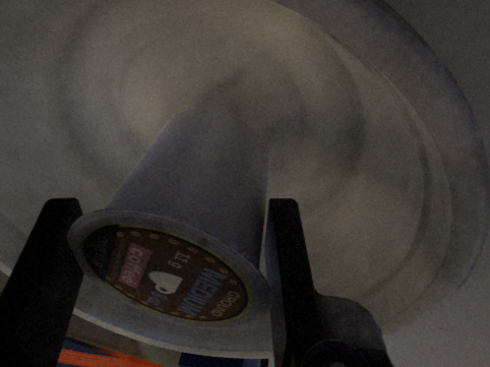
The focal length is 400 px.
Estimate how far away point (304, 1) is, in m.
0.061
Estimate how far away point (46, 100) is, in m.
0.142
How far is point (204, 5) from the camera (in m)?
0.119
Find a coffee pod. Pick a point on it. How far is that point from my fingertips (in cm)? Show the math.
Where the fingertips would meet: at (175, 211), depth: about 10.8 cm
Coffee pod: at (175, 202), depth: about 8.5 cm
Forward = object depth - fingertip depth = 8.5 - 10.8 = -2.3 cm
Right of the fingertips: about 0.3 cm
Down from the fingertips: about -0.6 cm
Distance = sqrt(forward^2 + right^2 + down^2) = sqrt((-2.3)^2 + 0.3^2 + (-0.6)^2) = 2.4 cm
